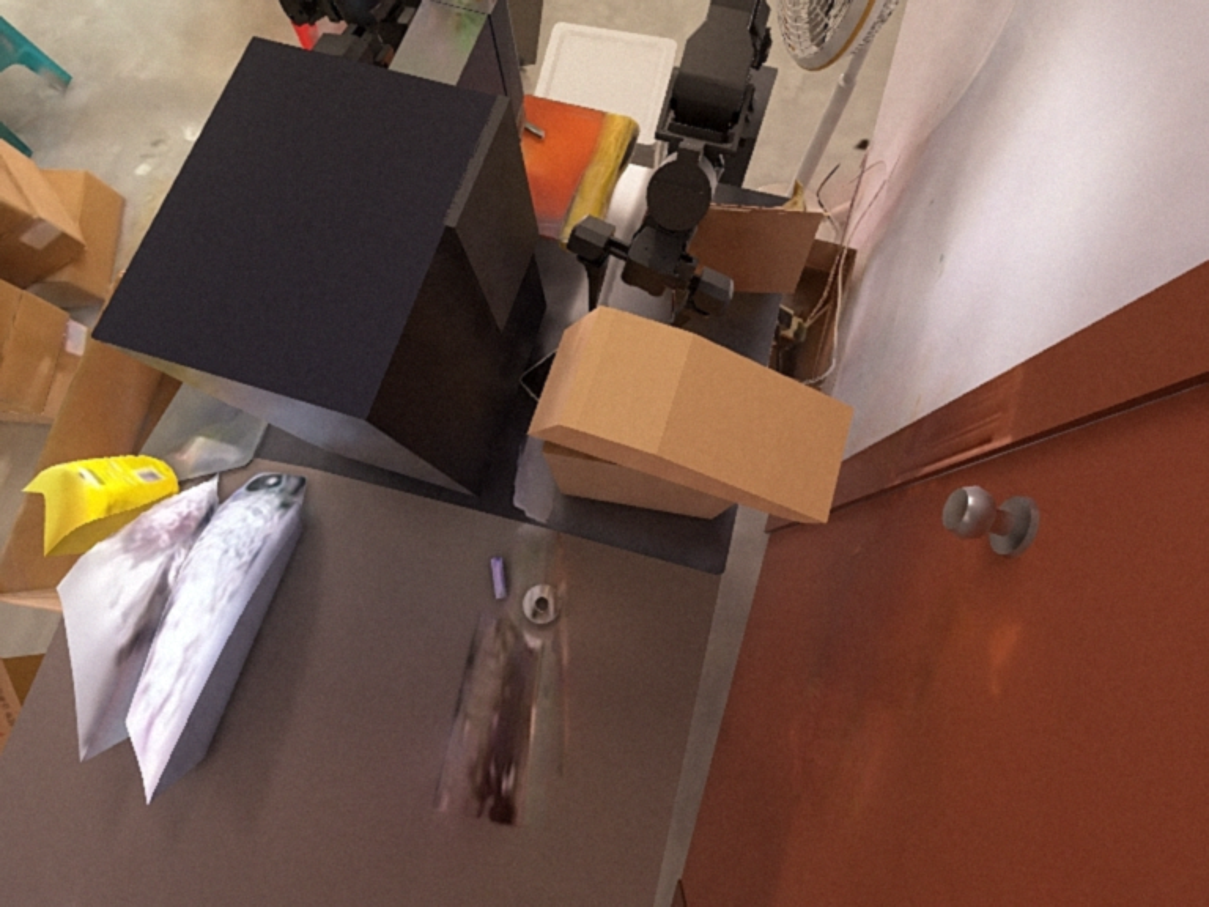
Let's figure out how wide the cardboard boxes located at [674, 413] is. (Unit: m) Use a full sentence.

The breadth of the cardboard boxes located at [674, 413] is about 0.129 m.

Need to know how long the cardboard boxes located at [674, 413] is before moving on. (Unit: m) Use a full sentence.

Taking its longest dimension, the cardboard boxes located at [674, 413] measures about 0.272 m.

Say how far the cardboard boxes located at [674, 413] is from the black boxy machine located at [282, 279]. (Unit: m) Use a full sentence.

A string stretched from the cardboard boxes located at [674, 413] to the black boxy machine located at [282, 279] would measure 0.323 m.

